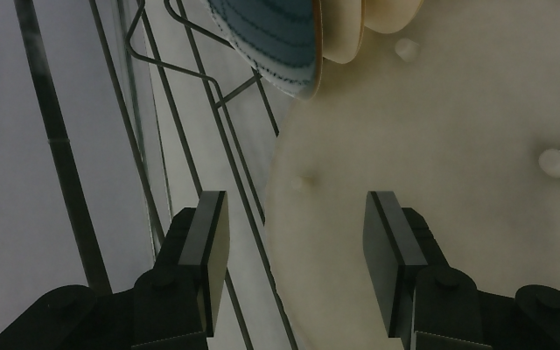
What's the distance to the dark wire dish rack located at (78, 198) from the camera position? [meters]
0.231

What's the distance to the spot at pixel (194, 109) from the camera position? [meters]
0.342

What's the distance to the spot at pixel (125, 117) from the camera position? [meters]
0.257

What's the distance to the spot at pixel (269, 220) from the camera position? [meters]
0.237

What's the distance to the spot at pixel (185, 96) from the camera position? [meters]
0.348

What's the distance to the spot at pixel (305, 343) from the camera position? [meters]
0.206

